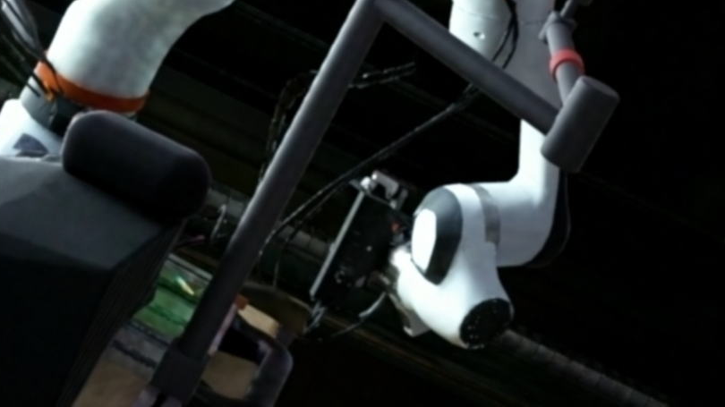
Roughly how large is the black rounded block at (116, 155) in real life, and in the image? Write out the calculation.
Real size ≈ 14.3 cm
Edge pixels: (67, 132), (206, 199)
Size in pixels = √((206 − 67)² + (199 − 132)²) = 154 px
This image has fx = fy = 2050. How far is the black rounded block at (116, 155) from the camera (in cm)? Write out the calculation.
Depth = focal length × real size ÷ size in pixels = 2050 × 14.3 ÷ 154 = 190.4 cm
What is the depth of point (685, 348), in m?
2.650
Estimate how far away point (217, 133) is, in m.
2.560
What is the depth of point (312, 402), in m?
3.115
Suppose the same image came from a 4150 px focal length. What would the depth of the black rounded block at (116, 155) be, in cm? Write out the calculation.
Depth = focal length × real size ÷ size in pixels = 4150 × 14.3 ÷ 154 = 385.4 cm
